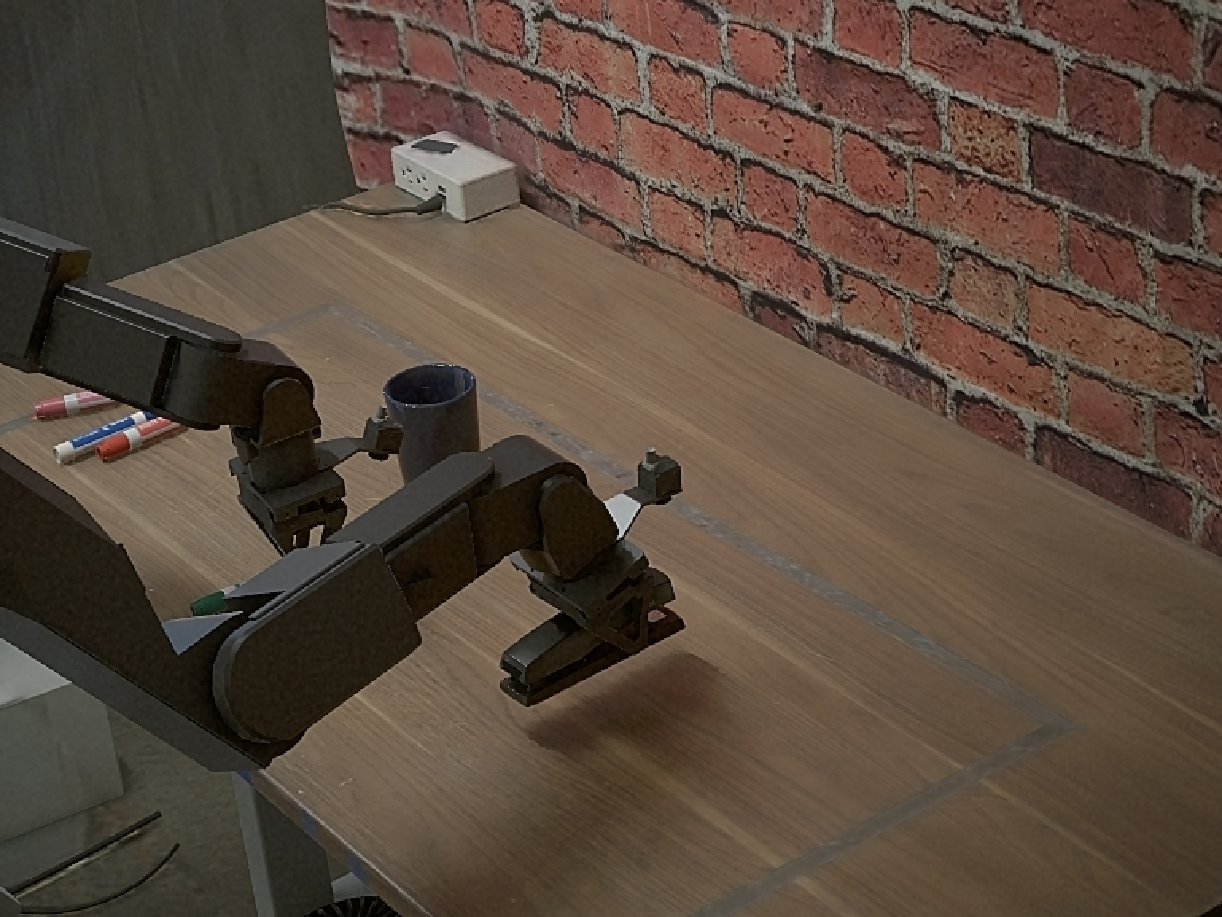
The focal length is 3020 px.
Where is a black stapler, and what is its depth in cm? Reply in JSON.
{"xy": [578, 658], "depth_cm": 230.9}
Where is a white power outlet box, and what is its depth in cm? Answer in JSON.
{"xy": [441, 166], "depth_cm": 317.6}
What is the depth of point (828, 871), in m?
2.13
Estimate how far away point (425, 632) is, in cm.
245.9
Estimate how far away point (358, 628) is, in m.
2.05
